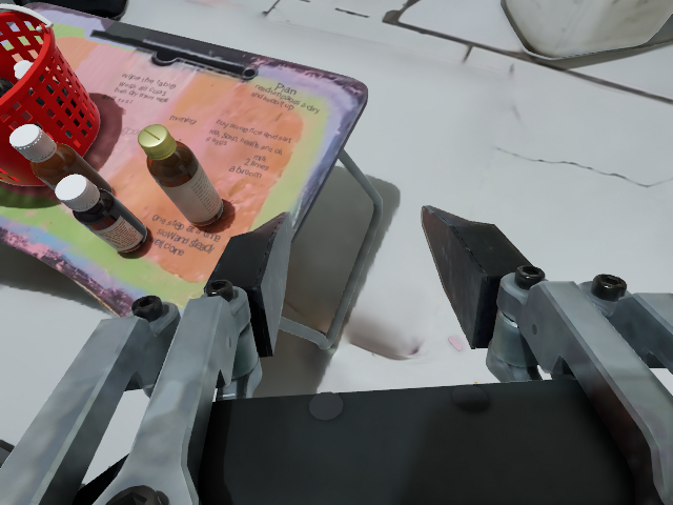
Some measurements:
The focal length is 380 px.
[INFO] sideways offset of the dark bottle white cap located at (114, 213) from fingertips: 0.241 metres to the left
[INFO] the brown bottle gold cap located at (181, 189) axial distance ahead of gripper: 0.254 metres
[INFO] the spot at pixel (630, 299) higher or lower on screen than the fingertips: Lower
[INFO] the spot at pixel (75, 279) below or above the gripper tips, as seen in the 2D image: Below
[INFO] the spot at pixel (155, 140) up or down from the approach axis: Down
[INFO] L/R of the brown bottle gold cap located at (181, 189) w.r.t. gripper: Left
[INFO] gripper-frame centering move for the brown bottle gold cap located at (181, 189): 0.167 metres to the left and 0.077 metres down
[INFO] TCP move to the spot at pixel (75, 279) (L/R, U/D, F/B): 0.312 metres to the left, 0.186 metres down and 0.253 metres forward
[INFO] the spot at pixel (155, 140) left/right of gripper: Left
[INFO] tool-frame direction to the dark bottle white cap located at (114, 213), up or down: Down
